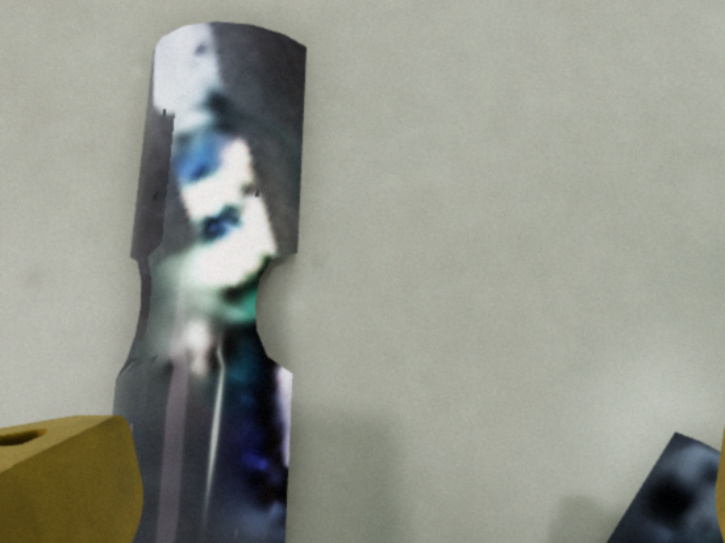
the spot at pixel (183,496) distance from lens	14.2 cm.
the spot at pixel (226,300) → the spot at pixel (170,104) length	4.4 cm.
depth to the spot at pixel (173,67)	17.0 cm.
